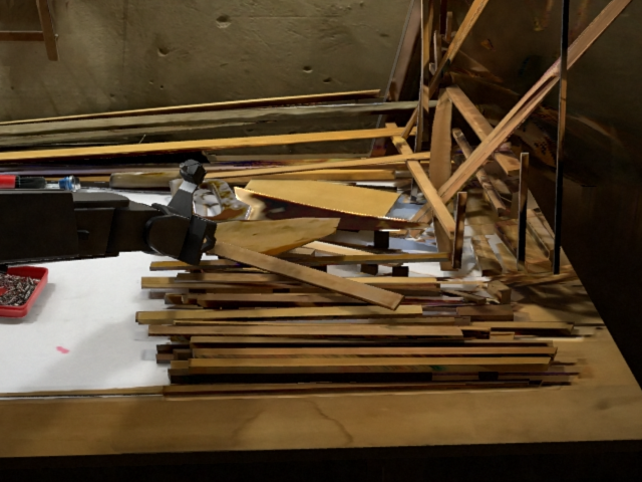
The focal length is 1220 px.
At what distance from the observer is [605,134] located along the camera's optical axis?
2.243m

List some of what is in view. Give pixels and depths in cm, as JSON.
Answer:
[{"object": "long wood strip", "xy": [296, 272], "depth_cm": 172.5}, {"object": "brown wood strip", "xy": [241, 364], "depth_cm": 156.1}, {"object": "wooden scraps", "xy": [534, 259], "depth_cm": 183.6}, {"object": "long wood slat", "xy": [98, 150], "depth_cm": 207.6}]

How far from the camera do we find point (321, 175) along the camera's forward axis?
205.0 centimetres

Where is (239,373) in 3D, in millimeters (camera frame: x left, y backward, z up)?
(105, -1561, -169)

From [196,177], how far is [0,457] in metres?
0.484

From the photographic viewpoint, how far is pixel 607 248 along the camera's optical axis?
235.7cm

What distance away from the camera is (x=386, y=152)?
2.228 m

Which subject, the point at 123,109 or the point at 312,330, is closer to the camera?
the point at 312,330

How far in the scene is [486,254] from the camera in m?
1.860

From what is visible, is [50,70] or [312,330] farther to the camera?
[50,70]

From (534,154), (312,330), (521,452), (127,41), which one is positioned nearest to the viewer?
(521,452)

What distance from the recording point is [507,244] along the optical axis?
74.67 inches

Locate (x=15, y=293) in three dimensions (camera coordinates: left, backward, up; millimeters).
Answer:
(438, -1744, -75)

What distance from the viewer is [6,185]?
2042mm

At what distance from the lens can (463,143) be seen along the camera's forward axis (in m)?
1.974

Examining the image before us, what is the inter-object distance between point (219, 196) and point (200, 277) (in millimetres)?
245

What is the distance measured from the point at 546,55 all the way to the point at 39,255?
1107mm

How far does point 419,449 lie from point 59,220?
1.661ft
